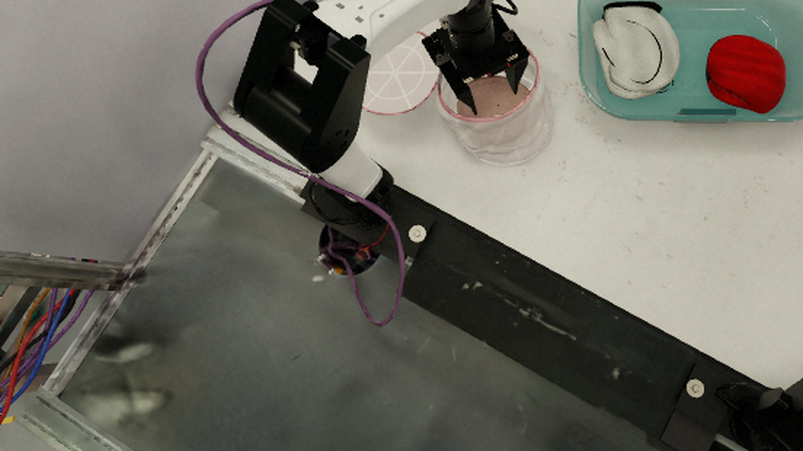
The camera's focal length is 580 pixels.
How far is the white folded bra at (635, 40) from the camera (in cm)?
94.1
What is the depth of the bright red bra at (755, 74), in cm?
83.8
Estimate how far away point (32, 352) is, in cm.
86.4
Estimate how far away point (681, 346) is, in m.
0.822
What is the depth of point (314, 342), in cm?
84.7
